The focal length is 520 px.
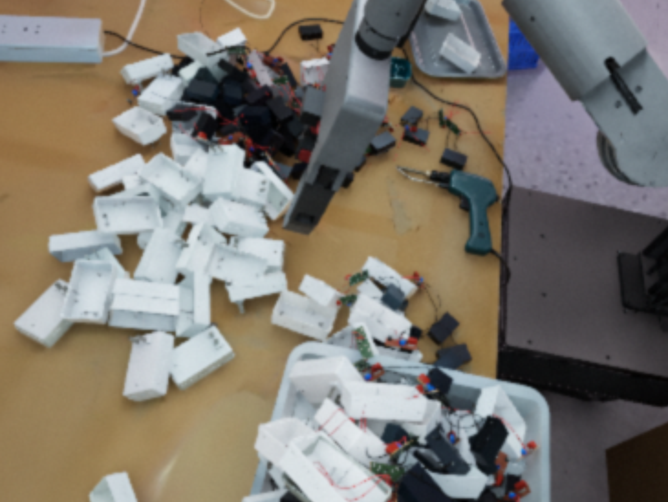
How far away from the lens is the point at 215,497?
2.172ft

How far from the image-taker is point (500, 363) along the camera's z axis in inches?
50.14

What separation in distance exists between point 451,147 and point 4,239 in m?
0.780

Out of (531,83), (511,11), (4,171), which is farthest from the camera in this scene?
(531,83)

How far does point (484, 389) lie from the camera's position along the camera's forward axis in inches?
25.28

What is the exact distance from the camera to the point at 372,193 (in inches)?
37.62

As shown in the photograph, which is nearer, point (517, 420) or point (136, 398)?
point (517, 420)

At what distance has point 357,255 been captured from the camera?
0.878 meters

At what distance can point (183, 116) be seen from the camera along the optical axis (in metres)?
0.935

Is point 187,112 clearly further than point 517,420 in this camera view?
Yes

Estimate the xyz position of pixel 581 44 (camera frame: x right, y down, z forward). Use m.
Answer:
(0.199, -0.165, 0.409)

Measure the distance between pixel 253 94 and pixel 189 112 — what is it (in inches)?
4.58

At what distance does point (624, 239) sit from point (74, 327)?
1.345m

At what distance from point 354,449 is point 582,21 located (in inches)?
16.34

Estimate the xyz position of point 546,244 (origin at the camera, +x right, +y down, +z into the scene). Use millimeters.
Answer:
(579, -17, 1363)

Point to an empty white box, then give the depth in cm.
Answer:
(237, 264), 82.4 cm

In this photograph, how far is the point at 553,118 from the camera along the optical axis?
226.9cm

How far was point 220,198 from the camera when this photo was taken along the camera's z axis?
831 mm
